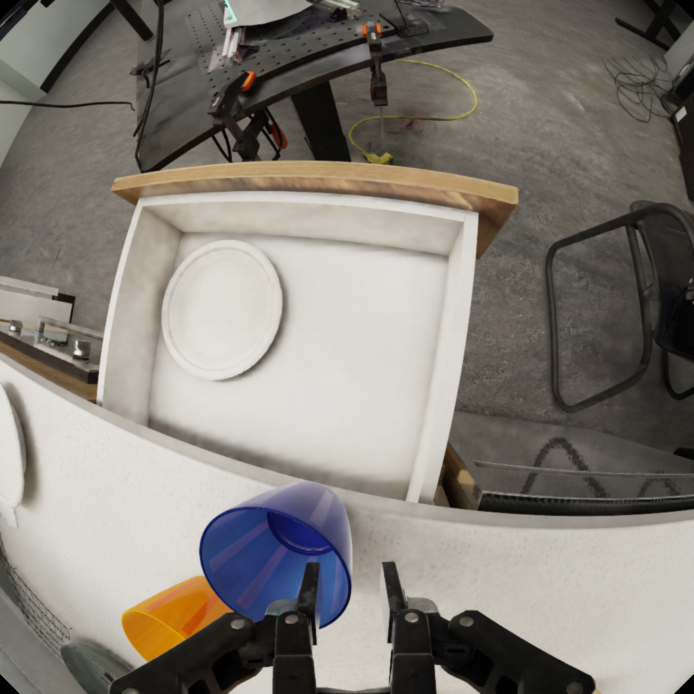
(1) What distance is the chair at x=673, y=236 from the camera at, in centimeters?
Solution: 51.1 cm
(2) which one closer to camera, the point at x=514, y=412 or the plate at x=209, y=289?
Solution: The plate at x=209, y=289
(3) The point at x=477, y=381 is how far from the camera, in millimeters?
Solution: 1026 mm
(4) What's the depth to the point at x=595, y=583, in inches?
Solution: 6.5 in
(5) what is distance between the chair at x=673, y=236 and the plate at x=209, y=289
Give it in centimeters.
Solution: 104.6 cm
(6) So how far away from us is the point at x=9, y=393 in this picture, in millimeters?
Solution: 272 mm
